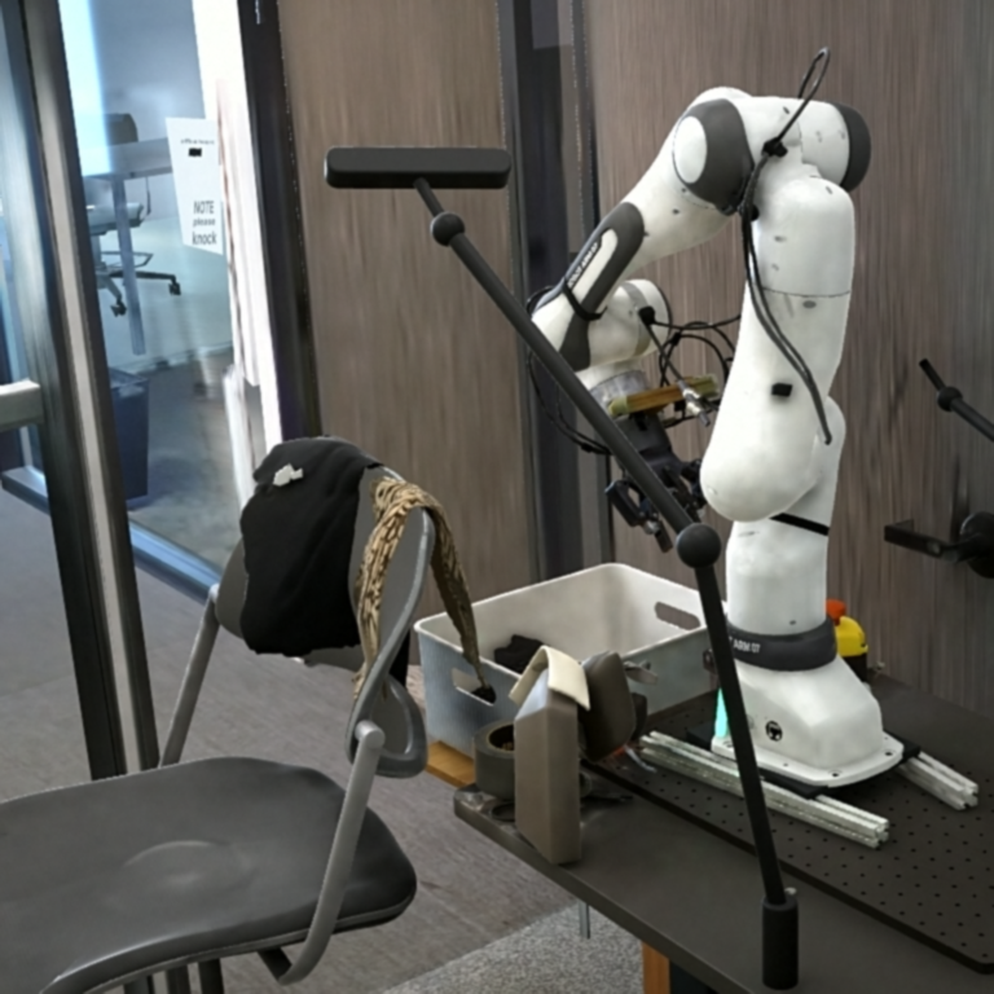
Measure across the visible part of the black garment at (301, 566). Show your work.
True size ~ 27.4 cm
Endpoints: (290, 657), (319, 437)
Size in pixels = sqrt((319 - 290)**2 + (657 - 437)**2) = 222 px
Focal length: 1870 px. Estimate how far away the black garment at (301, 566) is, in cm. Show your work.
Depth = focal length * true size / size in pixels = 1870 * 27.4 / 222 = 230.8 cm
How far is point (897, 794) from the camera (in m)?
2.051
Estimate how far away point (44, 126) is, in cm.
251.3
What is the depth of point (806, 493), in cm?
205.9
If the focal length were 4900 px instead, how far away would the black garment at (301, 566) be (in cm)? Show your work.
Depth = focal length * true size / size in pixels = 4900 * 27.4 / 222 = 604.8 cm
